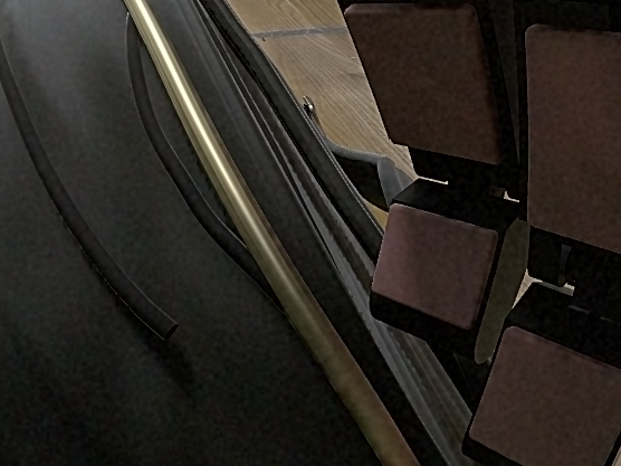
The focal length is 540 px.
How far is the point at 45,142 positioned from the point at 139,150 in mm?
15

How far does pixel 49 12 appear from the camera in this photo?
0.092 m

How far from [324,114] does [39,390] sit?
51.6 cm

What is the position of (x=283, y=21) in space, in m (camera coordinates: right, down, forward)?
(-0.039, -0.312, 0.751)

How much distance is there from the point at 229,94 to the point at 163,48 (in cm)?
1.4

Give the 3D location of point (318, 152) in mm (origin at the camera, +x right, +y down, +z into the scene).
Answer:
(3, -29, 191)

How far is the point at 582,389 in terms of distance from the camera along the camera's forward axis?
70 millimetres

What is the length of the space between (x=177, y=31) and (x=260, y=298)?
5.8 centimetres

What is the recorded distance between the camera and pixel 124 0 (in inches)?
3.70

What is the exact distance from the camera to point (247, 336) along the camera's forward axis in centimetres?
7.2

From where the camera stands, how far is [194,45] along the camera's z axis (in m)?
0.098

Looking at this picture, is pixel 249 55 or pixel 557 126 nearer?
pixel 557 126

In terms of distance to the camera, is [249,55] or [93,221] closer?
[93,221]

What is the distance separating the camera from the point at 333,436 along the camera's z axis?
71 mm

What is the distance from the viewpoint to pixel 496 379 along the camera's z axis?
3.17 inches

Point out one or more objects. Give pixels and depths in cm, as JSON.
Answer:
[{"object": "black backpack", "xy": [150, 334], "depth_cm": 6.7}]

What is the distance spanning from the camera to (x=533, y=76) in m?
0.061
